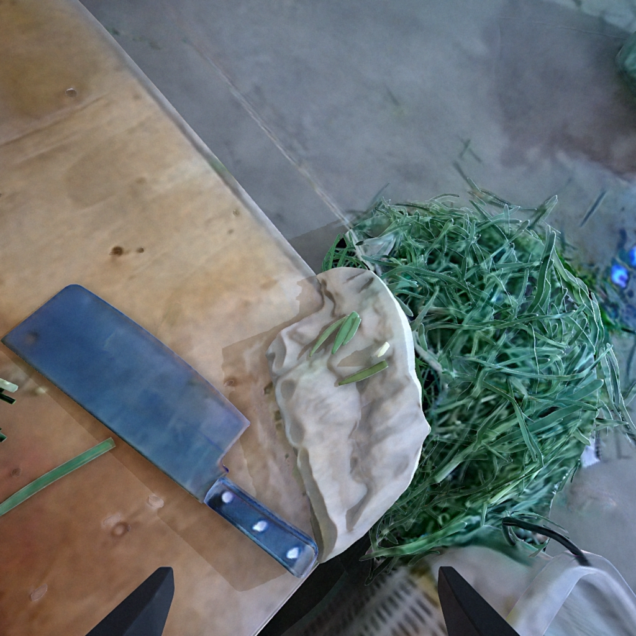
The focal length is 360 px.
### What vertical offset, in the gripper frame, lies between the cleaver at pixel 132,382 and the gripper's approach axis in mm?
Up 12 mm

### With respect to the gripper, is the green leaves at pixel 511,372 located on the left or on the right?
Right

### Am I to the right of the cleaver at pixel 132,382, meaning I should slide left? True or false?
True

### Is the gripper currently to the right of the surface at 534,444, so that it must move left? True or false?
False

### If the end effector travels 200 mm straight along where it's pointed, does it stop short of the long chive blade at pixel 11,501? True or false?
False

### L/R offset to the surface at 320,278 from the tips in mm?
Right 6 mm

### Looking down the gripper's axis, how far ahead of the tips is the beige cloth at pixel 322,396 in mm?
About 171 mm

### Ignoring left-right and up-down, how far ahead of the fingers along the gripper's axis is the green leaves at pixel 511,372 in mm?
About 338 mm

